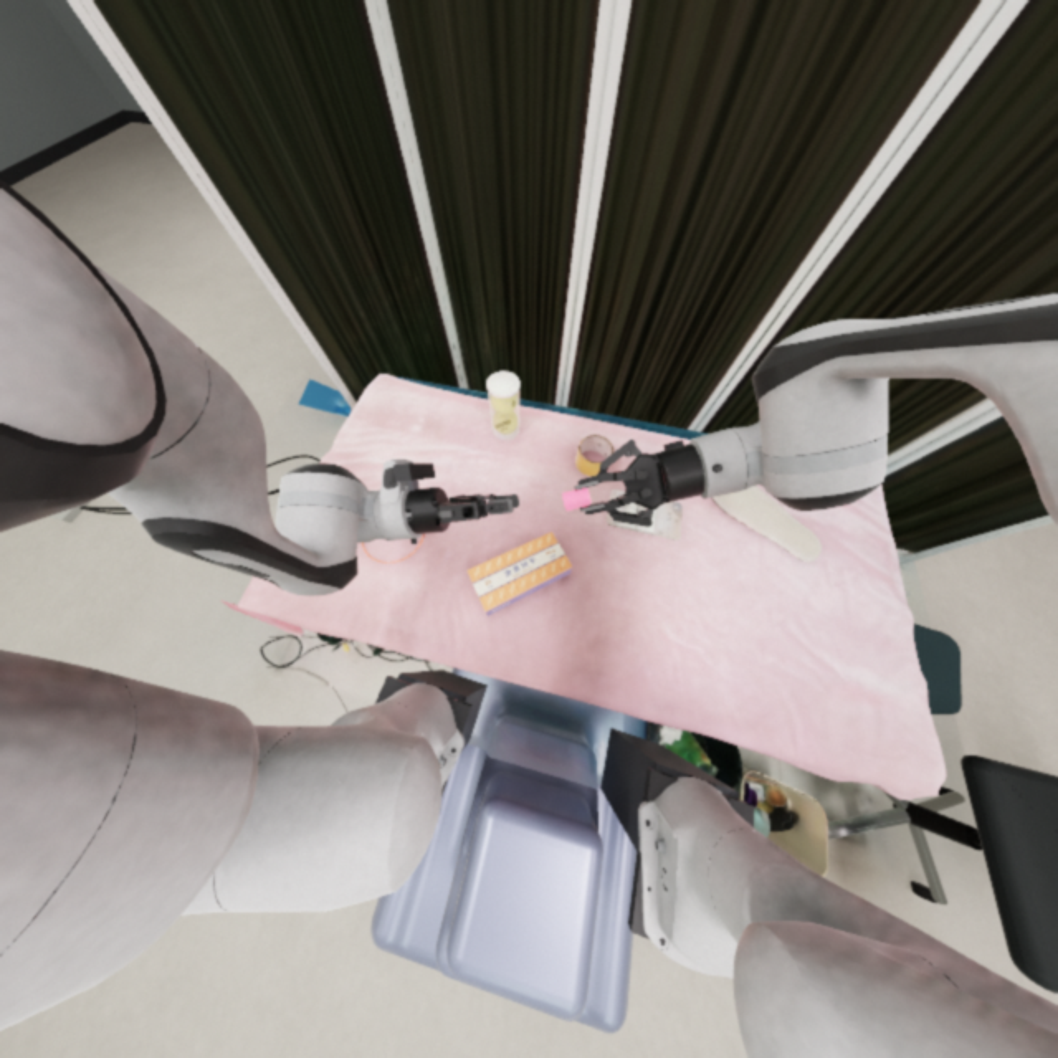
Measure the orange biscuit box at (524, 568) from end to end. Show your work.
Physical span ≈ 19.7 cm
Edges: (476, 593), (562, 550)
Apparent span = √((562 - 476)² + (593 - 550)²) = 96 px
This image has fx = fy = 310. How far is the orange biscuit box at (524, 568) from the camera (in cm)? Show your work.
Distance = focal length × physical span / apparent span = 310 × 19.7 / 96 = 63.6 cm
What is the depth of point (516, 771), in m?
0.660
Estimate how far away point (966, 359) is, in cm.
18.3
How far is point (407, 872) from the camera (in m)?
0.223
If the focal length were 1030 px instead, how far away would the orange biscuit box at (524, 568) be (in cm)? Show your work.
Distance = focal length × physical span / apparent span = 1030 × 19.7 / 96 = 211.4 cm
